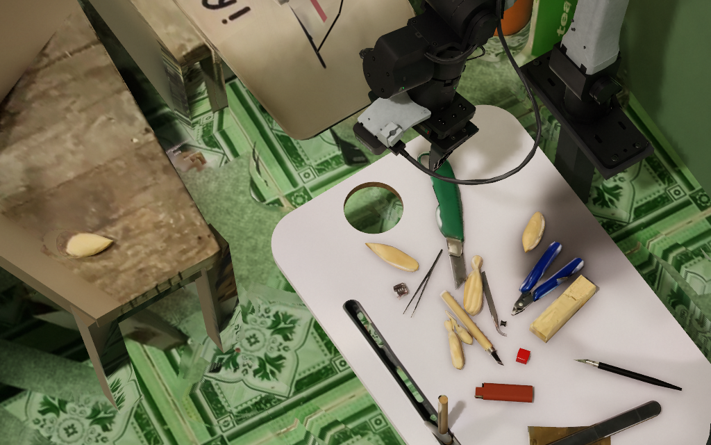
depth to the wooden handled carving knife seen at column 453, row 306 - 2.1 meters
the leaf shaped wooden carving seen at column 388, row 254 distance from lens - 2.1 meters
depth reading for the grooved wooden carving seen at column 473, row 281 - 2.1 meters
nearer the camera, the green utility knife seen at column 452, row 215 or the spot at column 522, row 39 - the green utility knife seen at column 452, row 215
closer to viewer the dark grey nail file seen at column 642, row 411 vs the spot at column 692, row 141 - the dark grey nail file seen at column 642, row 411
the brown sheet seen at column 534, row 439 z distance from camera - 2.0 meters
